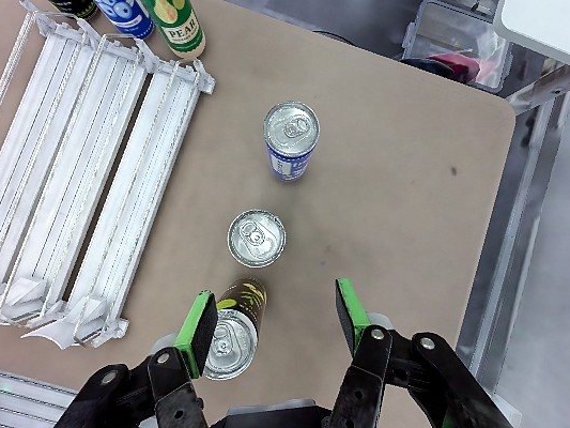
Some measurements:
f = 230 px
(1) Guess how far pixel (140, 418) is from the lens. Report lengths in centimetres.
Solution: Pixel (140, 418) sits about 9.3 cm away.
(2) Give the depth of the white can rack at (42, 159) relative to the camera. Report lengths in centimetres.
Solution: It's about 32.4 cm away.
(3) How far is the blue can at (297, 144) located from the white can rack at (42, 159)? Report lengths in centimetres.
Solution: About 36.0 cm.
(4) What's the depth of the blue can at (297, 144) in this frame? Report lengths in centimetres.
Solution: Maybe 21.0 cm.
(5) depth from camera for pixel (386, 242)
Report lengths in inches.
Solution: I'd estimate 13.2 in.
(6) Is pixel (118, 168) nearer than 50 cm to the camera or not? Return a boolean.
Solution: True
